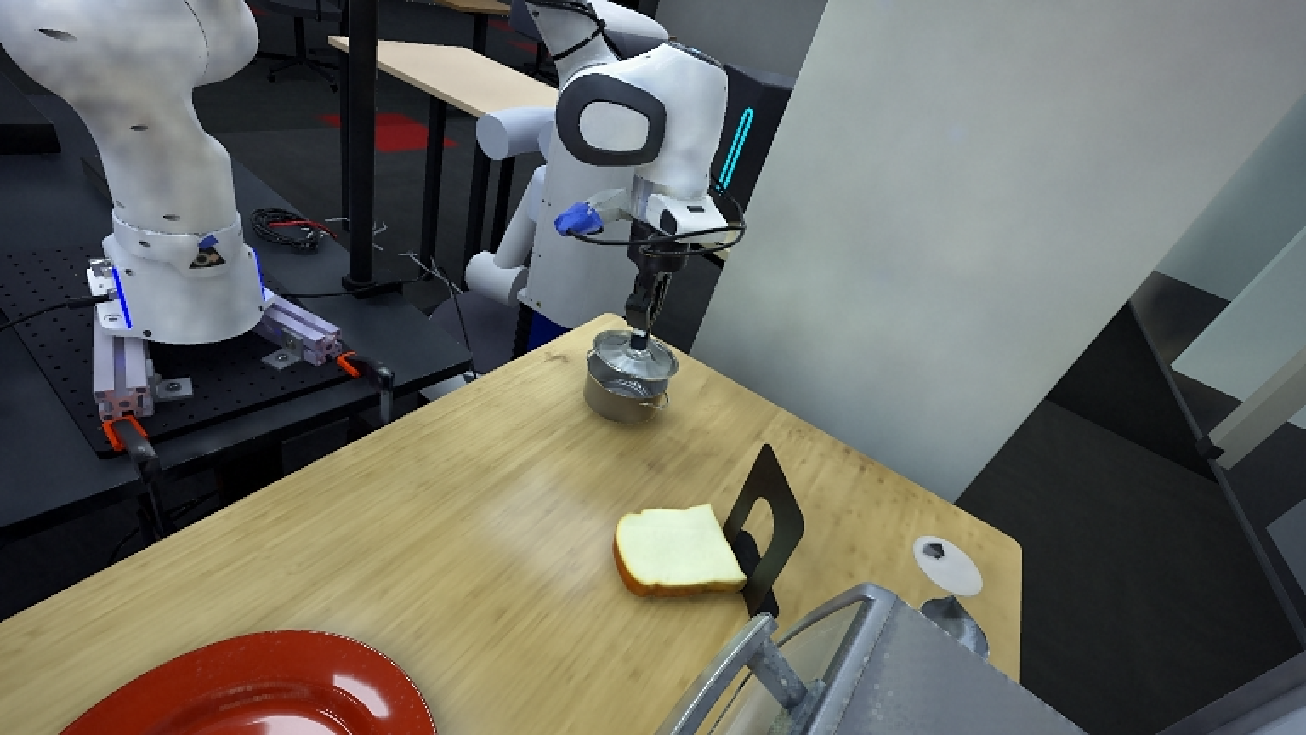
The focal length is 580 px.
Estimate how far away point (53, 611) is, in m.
0.45
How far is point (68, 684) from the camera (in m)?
0.42
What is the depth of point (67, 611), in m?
0.45
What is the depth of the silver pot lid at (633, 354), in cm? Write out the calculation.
Real size ~ 12.0 cm
Edges: (593, 341), (678, 369)
Size in pixels = sqrt((678 - 593)**2 + (369 - 341)**2) = 89 px
Distance = focal length * real size / size in pixels = 580 * 12.0 / 89 = 78.2 cm
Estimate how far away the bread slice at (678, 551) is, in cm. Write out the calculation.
Real size ~ 13.3 cm
Edges: (613, 557), (729, 547)
Size in pixels = sqrt((729 - 613)**2 + (557 - 547)**2) = 116 px
Distance = focal length * real size / size in pixels = 580 * 13.3 / 116 = 66.5 cm
